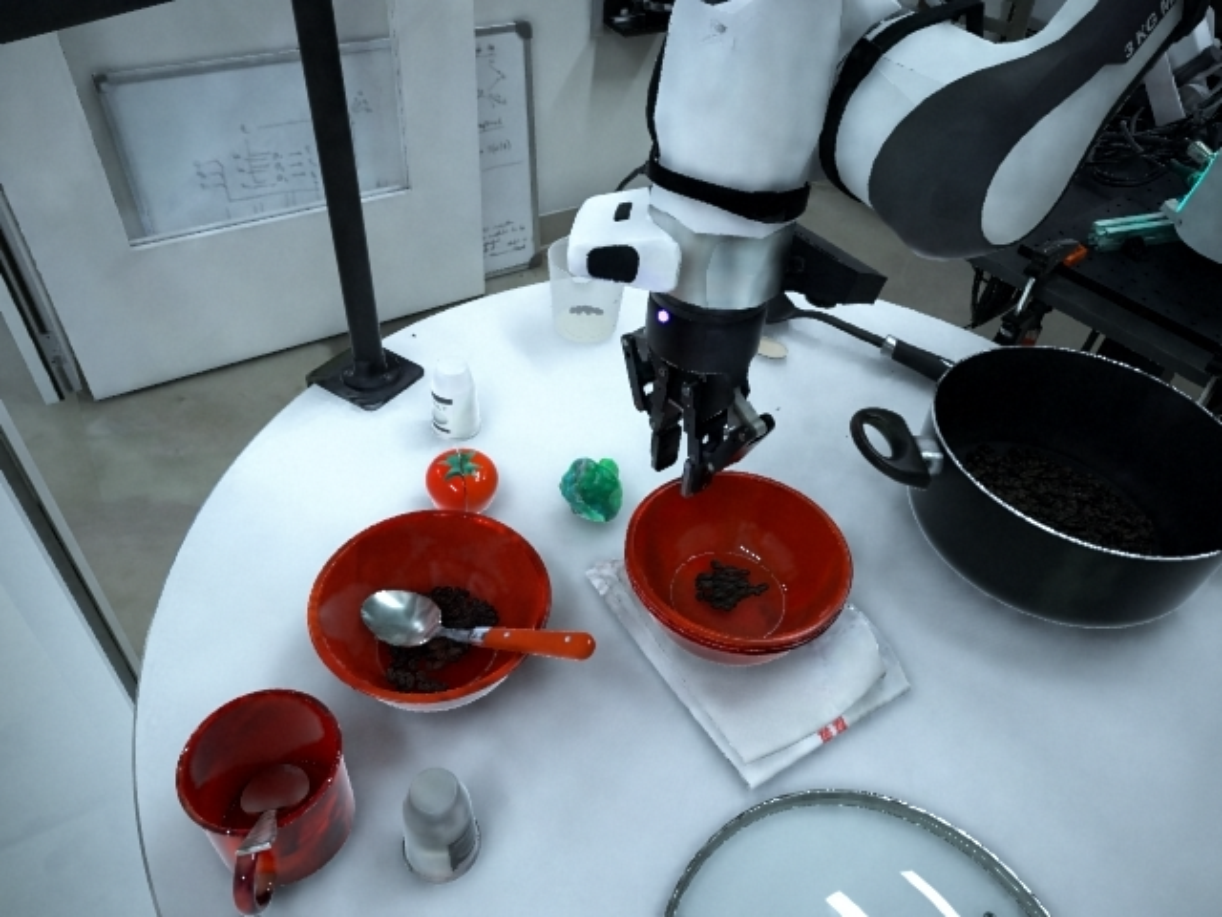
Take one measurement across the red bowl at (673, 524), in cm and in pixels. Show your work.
Actual size ~ 16.1 cm
Opposite edges: (626, 557), (851, 557)
Size in pixels = 851 - 626 = 225 px
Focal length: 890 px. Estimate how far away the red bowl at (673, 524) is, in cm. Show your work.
Depth = focal length * actual size / size in pixels = 890 * 16.1 / 225 = 63.7 cm
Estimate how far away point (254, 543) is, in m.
0.70
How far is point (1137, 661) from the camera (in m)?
0.67
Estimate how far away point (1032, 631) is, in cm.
68.2
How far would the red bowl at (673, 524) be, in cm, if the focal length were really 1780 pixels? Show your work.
Depth = focal length * actual size / size in pixels = 1780 * 16.1 / 225 = 127.4 cm
